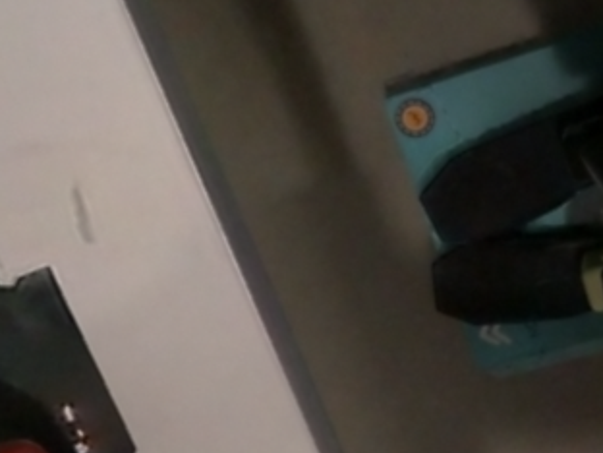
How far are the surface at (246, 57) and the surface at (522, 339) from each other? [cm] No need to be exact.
~37cm

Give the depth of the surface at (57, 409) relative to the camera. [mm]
~526mm

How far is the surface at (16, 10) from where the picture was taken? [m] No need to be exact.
~0.48m

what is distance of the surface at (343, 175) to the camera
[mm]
~1180mm

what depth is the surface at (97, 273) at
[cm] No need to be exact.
~50cm

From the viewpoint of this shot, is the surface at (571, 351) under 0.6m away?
no

